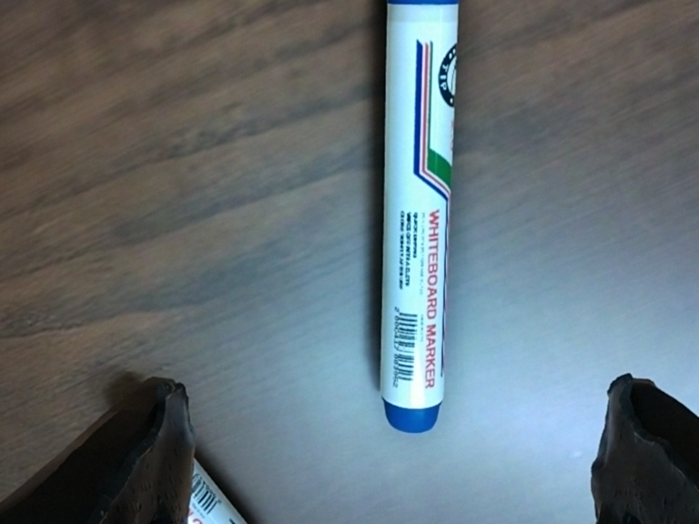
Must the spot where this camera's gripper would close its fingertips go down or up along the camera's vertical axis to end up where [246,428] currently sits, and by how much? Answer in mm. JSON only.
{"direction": "down", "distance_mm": 26}

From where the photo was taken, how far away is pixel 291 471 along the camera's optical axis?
0.228 meters

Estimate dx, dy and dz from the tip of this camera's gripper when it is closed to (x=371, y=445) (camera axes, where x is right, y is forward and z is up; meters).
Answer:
(0.001, 0.127, -0.031)

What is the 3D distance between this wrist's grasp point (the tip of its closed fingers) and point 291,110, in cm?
11.3

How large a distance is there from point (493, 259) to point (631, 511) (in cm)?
12.5

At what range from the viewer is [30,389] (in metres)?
0.223

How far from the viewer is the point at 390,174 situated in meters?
0.187

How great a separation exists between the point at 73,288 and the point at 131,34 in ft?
0.216

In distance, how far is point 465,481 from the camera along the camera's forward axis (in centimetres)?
22.8

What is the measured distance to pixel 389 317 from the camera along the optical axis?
0.650ft

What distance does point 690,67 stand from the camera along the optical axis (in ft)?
0.619

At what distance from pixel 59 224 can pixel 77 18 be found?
0.163 ft

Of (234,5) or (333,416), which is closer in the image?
(234,5)

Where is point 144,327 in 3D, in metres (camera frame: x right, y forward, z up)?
(-0.053, 0.215, -0.017)

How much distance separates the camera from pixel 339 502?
0.759 feet

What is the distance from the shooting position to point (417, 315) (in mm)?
194

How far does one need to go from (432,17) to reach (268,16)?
0.039 metres

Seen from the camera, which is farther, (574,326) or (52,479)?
(574,326)

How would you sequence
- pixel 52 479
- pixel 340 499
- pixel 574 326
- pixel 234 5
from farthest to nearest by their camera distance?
pixel 340 499 → pixel 574 326 → pixel 234 5 → pixel 52 479

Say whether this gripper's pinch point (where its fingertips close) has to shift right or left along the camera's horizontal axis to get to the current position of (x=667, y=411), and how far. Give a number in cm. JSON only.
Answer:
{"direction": "right", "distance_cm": 2.6}

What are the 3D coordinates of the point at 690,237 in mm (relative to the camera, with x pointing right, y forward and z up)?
(82, 202, 6)

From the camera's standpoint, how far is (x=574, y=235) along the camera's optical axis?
0.666ft

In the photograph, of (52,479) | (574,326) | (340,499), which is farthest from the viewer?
(340,499)

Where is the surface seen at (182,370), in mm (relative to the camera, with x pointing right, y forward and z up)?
(-44, 219, -28)

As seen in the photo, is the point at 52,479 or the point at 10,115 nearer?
the point at 52,479

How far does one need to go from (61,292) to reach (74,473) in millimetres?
154

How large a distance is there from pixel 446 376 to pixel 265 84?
87 mm
